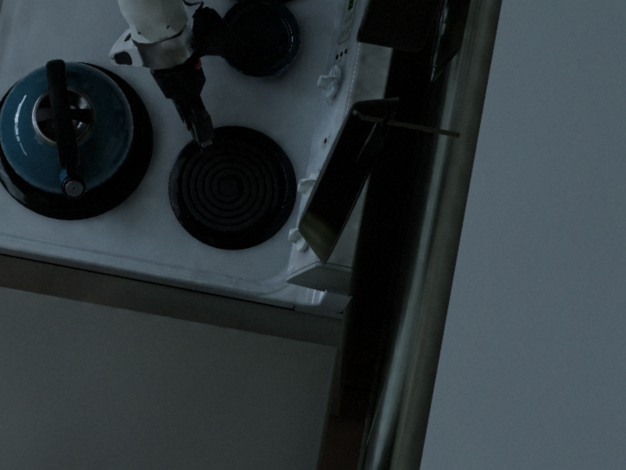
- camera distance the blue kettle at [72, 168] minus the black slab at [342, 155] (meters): 0.7
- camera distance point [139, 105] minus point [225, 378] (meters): 0.9
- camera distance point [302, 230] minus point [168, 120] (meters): -0.8
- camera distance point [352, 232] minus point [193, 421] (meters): 0.6
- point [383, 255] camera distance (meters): 5.3
